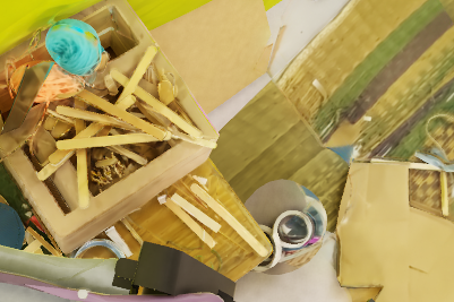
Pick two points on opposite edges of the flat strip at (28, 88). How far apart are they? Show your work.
Physical size: about 8.0 cm
Edge pixels: (7, 132), (43, 60)
Size in pixels = sqrt((43 - 7)^2 + (132 - 60)^2) = 80 px
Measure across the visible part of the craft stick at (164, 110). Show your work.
Physical size: about 8.5 cm
Edge pixels: (134, 89), (201, 137)
Size in pixels = sqrt((201 - 134)^2 + (137 - 89)^2) = 82 px
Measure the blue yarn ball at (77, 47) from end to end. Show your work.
Physical size: about 6.4 cm
Edge pixels: (53, 23), (98, 68)
Size in pixels = sqrt((98 - 53)^2 + (68 - 23)^2) = 64 px
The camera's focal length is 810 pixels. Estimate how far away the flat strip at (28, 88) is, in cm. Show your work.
Depth = focal length * physical size / size in pixels = 810 * 8.0 / 80 = 81.0 cm
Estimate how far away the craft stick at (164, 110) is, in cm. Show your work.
Depth = focal length * physical size / size in pixels = 810 * 8.5 / 82 = 84.0 cm
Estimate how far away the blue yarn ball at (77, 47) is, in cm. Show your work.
Depth = focal length * physical size / size in pixels = 810 * 6.4 / 64 = 81.0 cm
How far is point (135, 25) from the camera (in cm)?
85.0
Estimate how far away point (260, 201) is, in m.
1.061
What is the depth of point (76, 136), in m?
0.802
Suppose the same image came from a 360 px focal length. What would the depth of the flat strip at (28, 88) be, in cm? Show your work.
Depth = focal length * physical size / size in pixels = 360 * 8.0 / 80 = 36.0 cm
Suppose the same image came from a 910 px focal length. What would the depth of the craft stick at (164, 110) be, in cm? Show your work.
Depth = focal length * physical size / size in pixels = 910 * 8.5 / 82 = 94.3 cm
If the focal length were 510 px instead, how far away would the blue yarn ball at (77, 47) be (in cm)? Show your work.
Depth = focal length * physical size / size in pixels = 510 * 6.4 / 64 = 51.0 cm
